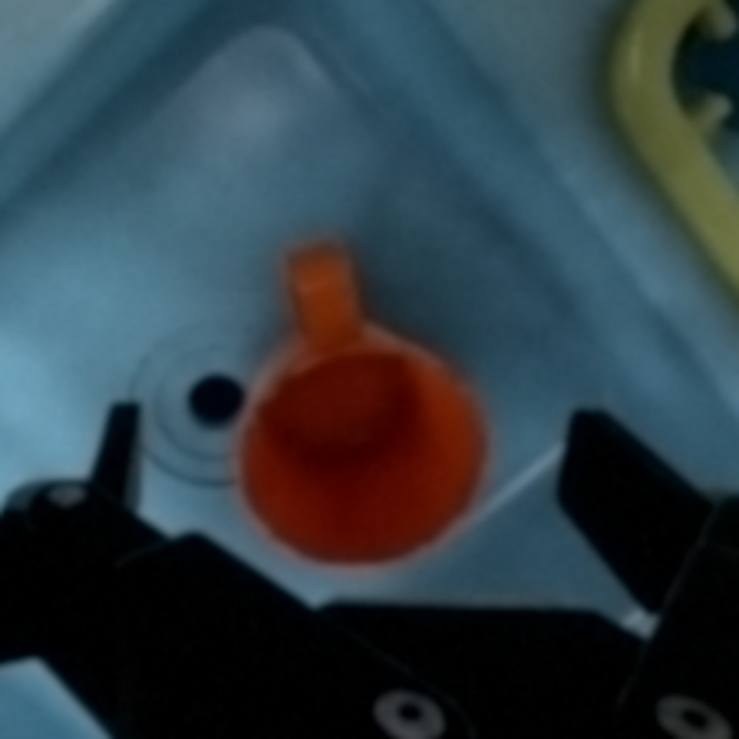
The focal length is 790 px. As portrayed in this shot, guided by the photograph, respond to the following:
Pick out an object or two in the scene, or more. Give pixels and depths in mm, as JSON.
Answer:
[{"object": "orange cup", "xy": [397, 420], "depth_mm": 220}]

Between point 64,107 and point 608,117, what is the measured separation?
0.104m

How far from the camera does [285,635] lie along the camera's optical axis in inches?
3.14

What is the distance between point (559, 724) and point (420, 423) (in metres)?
0.130

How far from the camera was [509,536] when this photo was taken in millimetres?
236

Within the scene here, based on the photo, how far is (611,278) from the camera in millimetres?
180

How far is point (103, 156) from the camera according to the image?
185 mm

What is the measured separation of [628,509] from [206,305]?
11.1cm

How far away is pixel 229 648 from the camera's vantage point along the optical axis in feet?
0.256

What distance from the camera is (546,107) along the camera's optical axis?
6.07 inches

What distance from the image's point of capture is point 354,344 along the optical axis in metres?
0.169

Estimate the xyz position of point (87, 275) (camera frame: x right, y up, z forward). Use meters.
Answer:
(-0.073, 0.024, 0.194)

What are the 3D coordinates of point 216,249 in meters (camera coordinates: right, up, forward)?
(-0.040, 0.031, 0.199)

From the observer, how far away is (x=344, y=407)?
21.9 cm
